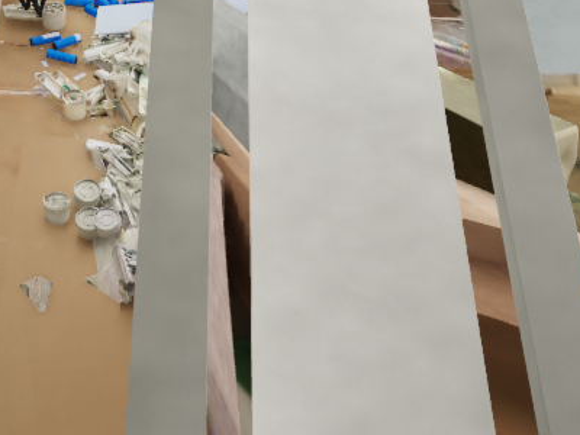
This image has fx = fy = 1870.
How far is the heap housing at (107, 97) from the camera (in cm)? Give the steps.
Physical size ≈ 11.0 cm
Edge pixels: (99, 114), (121, 72)
Size in pixels = √((121 − 99)² + (114 − 72)²) = 47 px
Depth = focal length × physical size / size in pixels = 1870 × 11.0 / 47 = 437.7 cm
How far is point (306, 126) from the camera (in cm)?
318.8
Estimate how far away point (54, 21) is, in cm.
461.6
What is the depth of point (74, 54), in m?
4.56
